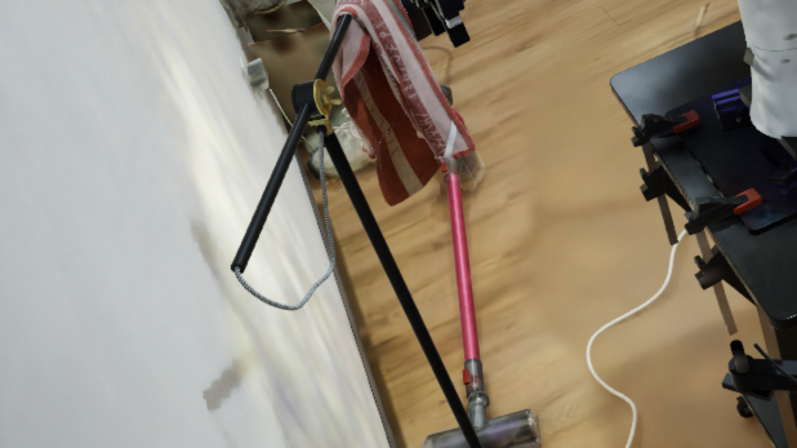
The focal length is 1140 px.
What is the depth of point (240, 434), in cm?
129.0
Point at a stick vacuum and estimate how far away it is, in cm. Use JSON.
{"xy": [525, 430], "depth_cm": 241.0}
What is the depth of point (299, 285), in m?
2.269
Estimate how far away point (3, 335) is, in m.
0.794
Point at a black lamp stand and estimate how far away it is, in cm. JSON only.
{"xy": [316, 94], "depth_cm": 137.6}
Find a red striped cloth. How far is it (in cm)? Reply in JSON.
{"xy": [415, 147], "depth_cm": 177.1}
